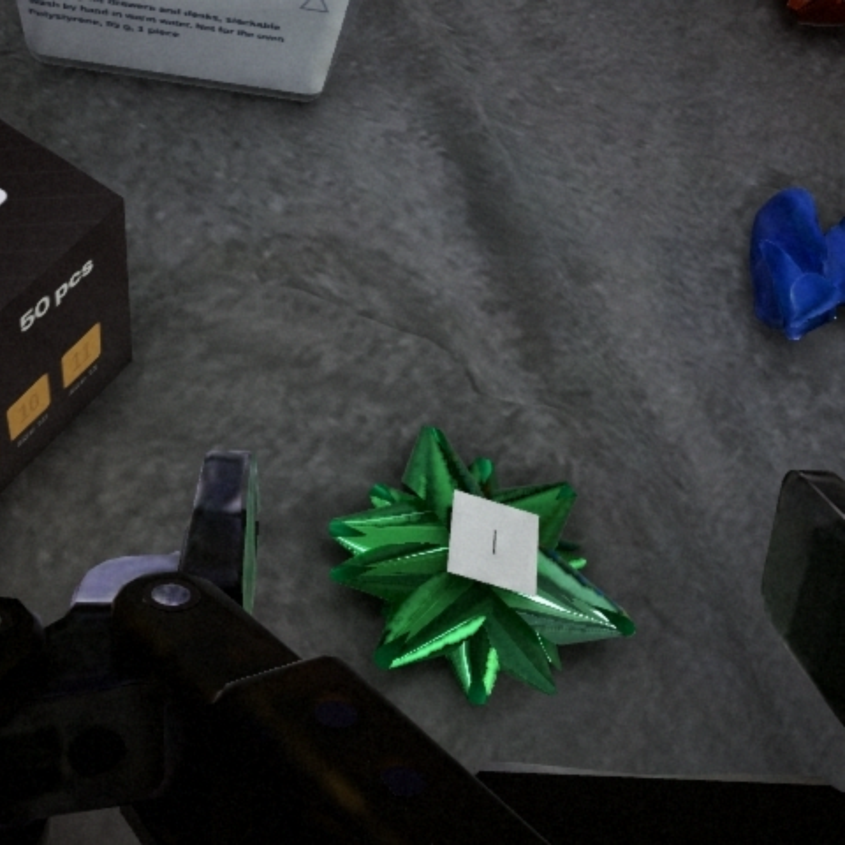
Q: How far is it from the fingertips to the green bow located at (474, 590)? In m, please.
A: approximately 0.075 m
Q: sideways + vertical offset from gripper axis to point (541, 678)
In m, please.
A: right: 0.020 m; down: 0.066 m
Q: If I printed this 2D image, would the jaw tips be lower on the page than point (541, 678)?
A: no
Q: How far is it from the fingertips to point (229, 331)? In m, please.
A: approximately 0.125 m
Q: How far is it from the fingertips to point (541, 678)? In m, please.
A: approximately 0.087 m
